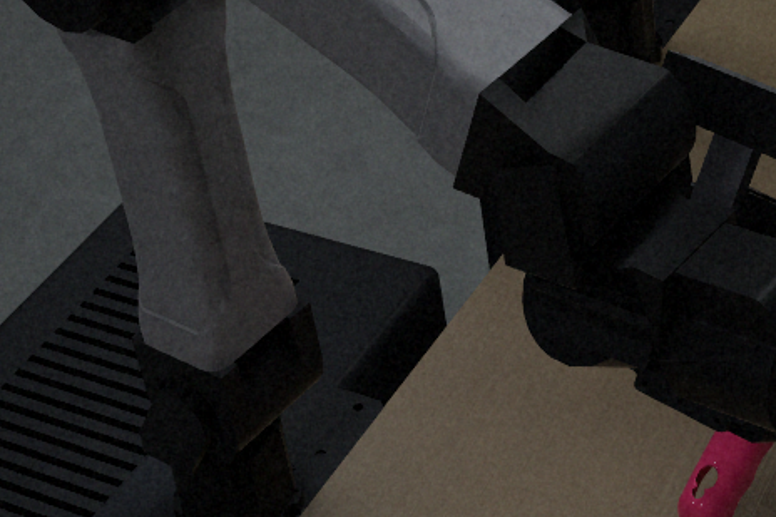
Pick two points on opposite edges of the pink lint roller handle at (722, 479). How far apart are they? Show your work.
Real span: about 2.6 cm
Opposite edges: (696, 465), (745, 491)
Apparent span = sqrt((745 - 696)^2 + (491 - 465)^2) = 55 px
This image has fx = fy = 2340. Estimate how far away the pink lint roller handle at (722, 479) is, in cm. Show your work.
Depth = focal length * real span / apparent span = 2340 * 2.6 / 55 = 110.6 cm
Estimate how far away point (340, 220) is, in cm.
266.0
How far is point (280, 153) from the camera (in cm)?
277.8
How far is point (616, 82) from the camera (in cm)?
89.8
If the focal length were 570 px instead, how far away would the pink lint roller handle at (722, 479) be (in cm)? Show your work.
Depth = focal length * real span / apparent span = 570 * 2.6 / 55 = 26.9 cm
